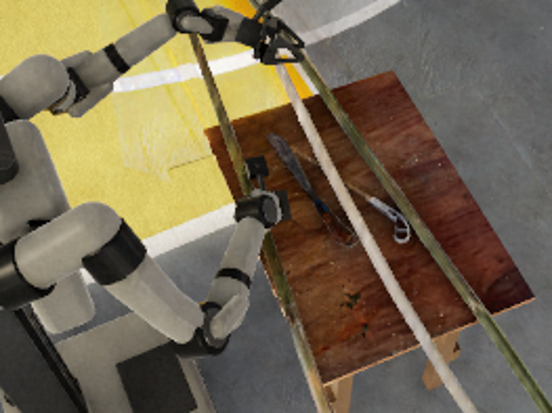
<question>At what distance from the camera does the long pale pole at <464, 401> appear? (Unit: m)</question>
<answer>about 1.61m</answer>
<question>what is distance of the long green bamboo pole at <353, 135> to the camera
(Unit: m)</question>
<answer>about 1.96m</answer>
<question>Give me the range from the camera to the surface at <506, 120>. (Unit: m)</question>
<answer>about 2.88m</answer>
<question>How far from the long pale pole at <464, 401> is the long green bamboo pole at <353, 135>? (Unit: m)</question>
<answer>about 0.67m</answer>
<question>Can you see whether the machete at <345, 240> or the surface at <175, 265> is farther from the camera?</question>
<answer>the surface at <175, 265></answer>
